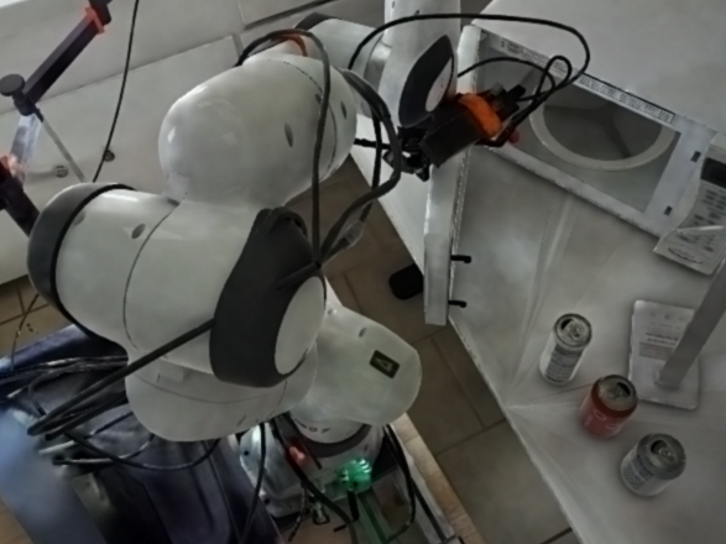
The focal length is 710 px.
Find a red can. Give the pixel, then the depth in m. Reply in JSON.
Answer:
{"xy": [605, 422], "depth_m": 1.061}

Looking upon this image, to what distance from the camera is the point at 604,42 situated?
1129 mm

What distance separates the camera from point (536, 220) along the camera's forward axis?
4.384 feet

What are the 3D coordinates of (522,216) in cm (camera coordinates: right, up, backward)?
(30.3, 10.5, -134.3)

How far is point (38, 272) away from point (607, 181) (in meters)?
1.07

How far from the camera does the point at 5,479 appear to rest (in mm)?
1005

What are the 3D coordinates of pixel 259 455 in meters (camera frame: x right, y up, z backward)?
(-0.150, -0.264, -1.021)

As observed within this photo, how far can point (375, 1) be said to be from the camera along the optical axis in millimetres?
1842

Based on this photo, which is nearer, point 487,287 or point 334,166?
point 334,166

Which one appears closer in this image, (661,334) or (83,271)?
(83,271)

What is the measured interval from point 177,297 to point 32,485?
71.9 cm

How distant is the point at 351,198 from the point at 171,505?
147.5cm

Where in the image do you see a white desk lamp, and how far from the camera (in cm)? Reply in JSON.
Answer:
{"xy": [669, 375], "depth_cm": 111.3}

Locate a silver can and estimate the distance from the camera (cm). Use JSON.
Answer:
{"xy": [572, 329], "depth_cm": 105.6}

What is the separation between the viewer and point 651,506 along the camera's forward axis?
1.07 metres

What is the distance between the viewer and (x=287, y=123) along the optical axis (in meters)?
0.49

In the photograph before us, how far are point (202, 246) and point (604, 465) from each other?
0.87m

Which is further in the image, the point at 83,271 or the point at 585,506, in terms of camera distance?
the point at 585,506

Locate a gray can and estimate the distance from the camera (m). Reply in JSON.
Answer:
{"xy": [648, 477], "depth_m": 1.004}

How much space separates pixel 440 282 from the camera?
109.4 centimetres

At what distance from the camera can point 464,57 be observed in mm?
1138
